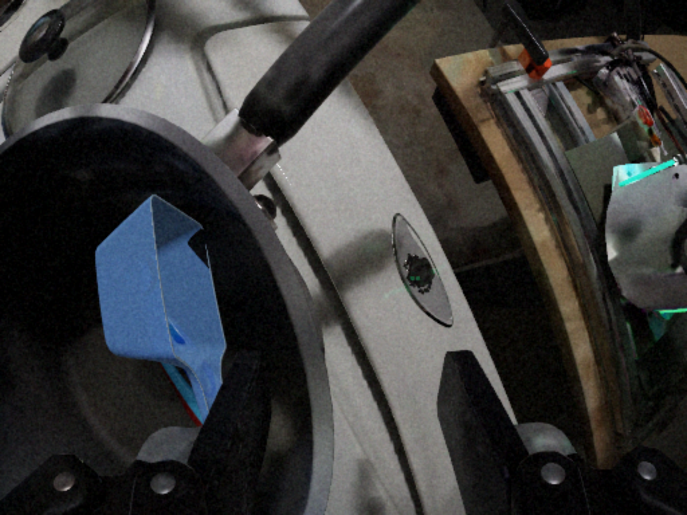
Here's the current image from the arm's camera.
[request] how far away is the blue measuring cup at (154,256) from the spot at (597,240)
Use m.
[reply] 0.396 m
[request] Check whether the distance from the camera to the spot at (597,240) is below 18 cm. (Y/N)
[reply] N
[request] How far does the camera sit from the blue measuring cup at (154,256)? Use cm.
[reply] 13.0 cm
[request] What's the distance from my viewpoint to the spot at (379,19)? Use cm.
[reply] 8.4 cm
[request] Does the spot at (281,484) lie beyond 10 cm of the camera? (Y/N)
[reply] Y
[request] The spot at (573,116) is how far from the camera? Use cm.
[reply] 32.3 cm
